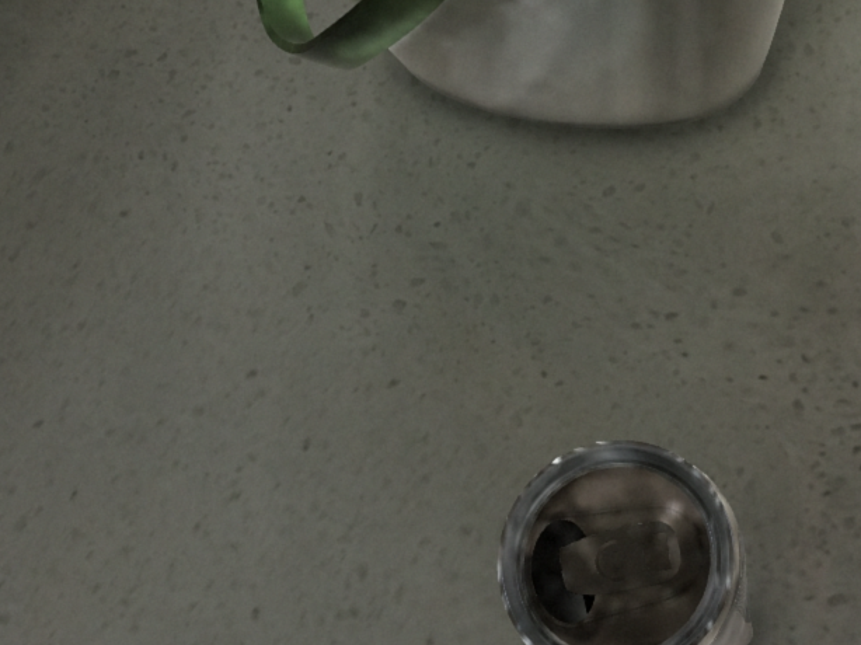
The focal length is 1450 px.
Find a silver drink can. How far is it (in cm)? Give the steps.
Position in the image: (651, 579)
Opposite edges: (525, 643), (730, 507)
Apparent size = sqrt((730 - 525)^2 + (643 - 507)^2) = 246 px
Actual size: about 5.5 cm
Distance from the camera = focal length * actual size / apparent size = 1450 * 5.5 / 246 = 32.4 cm
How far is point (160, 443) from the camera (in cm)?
52.0
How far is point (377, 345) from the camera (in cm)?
51.2
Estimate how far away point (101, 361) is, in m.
0.532
